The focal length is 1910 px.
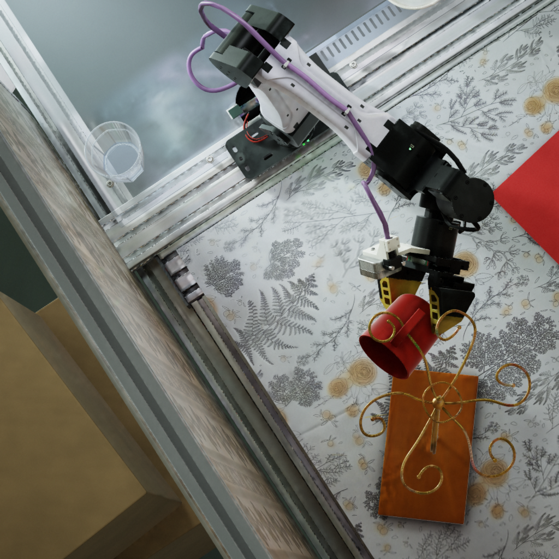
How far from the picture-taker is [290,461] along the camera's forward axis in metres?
2.815

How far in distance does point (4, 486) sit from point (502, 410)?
2.439 feet

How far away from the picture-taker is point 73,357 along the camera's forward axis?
3.175 metres

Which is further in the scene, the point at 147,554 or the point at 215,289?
the point at 147,554

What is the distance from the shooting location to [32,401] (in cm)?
284.2

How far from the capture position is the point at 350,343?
9.161 ft

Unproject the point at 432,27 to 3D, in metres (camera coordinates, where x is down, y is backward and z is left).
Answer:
(-0.379, -2.858, -0.230)

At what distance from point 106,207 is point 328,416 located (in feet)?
1.527

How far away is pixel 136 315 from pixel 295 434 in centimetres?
41.9

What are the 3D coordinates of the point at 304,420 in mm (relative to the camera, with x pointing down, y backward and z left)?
(206, -2781, -36)

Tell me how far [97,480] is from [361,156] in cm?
70.0

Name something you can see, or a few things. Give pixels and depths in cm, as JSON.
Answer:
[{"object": "clear glass cup", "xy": [105, 154], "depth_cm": 286.1}, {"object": "ornament stand", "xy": [441, 476], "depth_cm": 237.7}]

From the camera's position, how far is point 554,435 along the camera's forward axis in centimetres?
273.6

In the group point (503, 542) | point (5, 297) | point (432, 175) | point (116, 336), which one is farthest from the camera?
point (5, 297)

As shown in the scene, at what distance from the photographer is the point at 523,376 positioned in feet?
9.040

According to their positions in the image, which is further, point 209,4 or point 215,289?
point 215,289

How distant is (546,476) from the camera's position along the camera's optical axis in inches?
107.41

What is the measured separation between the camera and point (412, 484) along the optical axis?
107.45 inches
